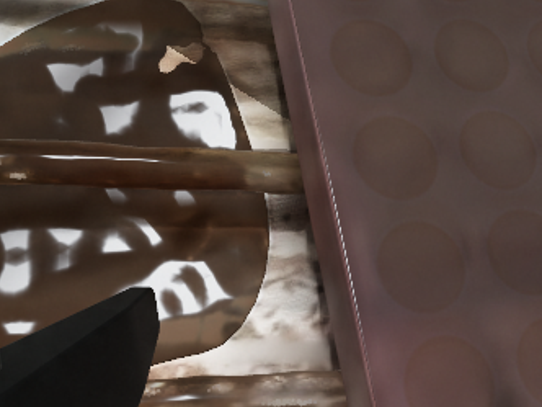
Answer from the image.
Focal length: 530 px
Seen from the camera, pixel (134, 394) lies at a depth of 9.4 cm.
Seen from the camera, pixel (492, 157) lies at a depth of 18.6 cm.
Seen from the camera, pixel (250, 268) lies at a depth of 21.7 cm.
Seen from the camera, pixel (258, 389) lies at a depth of 16.8 cm.
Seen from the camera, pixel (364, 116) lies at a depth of 18.3 cm.
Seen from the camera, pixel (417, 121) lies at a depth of 18.6 cm.
